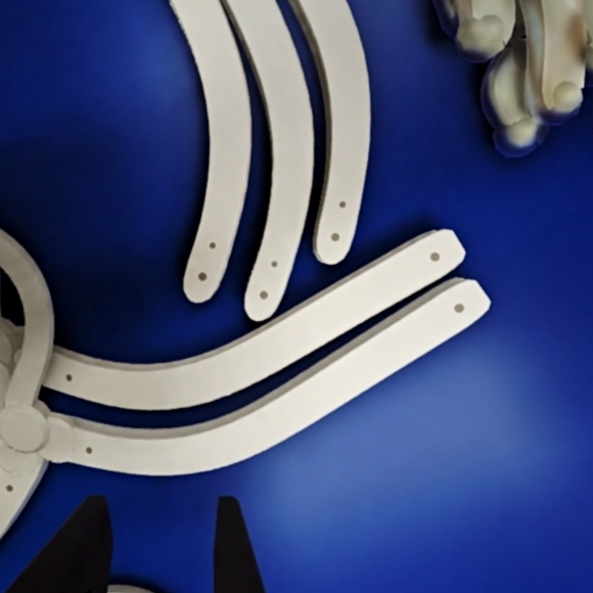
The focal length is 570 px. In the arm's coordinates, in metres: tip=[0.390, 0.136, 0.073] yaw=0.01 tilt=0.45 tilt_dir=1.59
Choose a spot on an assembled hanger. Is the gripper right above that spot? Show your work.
Assembled hanger: at (21, 451)
Where the gripper would land: (193, 420)
Offset right in the image: about -0.045 m
Offset up in the image: about -0.005 m
Image right, in the arm's axes = (cos(yaw), sin(yaw)) = (cos(0.01), sin(0.01)) = (1.000, 0.010)
Image up, in the arm's axes = (-sin(yaw), cos(yaw)) = (-0.010, 1.000)
Move = offset right * image right + offset up * image up = -0.045 * (1.000, 0.010) + (-0.005) * (-0.010, 1.000) = (-0.045, -0.005) m
New position = tip + move = (0.390, 0.136) + (-0.045, -0.005) = (0.345, 0.131) m
Distance to move = sqrt((-0.045)^2 + (-0.005)^2) = 0.045 m
Lined up (within 0.02 m)? 0.045 >= 0.02, so no
